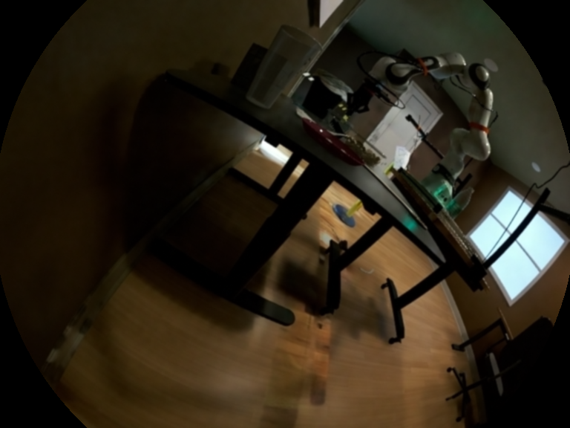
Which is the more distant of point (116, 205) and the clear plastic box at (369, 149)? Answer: the clear plastic box at (369, 149)
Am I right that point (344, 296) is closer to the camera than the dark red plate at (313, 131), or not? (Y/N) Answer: N
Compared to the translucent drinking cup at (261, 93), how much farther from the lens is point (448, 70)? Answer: 143 millimetres
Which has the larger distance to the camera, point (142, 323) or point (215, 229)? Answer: point (215, 229)
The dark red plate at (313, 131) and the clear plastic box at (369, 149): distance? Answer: 381 millimetres
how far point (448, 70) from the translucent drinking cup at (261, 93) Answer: 828 millimetres
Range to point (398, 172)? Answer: 977 millimetres
